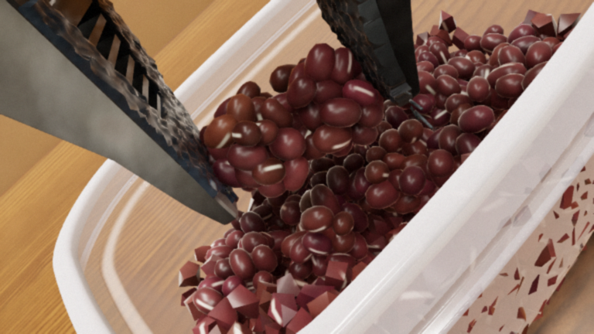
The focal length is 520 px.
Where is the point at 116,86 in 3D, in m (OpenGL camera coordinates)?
(-0.029, 0.013, -0.083)

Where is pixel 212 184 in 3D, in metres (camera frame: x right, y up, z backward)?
(-0.017, -0.004, -0.106)

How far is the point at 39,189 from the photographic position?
400 millimetres

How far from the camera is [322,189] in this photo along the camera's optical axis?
0.468 feet

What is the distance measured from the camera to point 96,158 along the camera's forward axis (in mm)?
381

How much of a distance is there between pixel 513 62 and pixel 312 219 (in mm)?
69

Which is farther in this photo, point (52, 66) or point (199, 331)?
point (199, 331)

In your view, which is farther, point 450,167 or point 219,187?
point 450,167

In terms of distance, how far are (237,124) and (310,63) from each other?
0.064ft

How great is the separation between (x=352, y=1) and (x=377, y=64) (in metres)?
0.014

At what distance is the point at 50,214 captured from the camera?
0.354 meters

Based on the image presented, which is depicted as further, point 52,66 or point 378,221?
point 378,221

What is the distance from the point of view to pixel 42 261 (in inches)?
12.25

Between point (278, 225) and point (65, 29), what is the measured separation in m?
0.099

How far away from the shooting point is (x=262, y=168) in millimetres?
109

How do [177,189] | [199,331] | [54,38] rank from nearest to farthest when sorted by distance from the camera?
[54,38] < [177,189] < [199,331]

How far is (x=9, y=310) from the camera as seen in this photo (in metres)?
0.291

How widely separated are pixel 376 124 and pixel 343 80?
1.1 cm

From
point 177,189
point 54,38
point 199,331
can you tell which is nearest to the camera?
point 54,38

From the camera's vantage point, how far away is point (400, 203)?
14.2 cm

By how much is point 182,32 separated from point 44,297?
287 millimetres

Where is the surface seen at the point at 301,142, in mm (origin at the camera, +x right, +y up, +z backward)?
(1, 5, -110)

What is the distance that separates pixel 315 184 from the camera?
0.495 ft
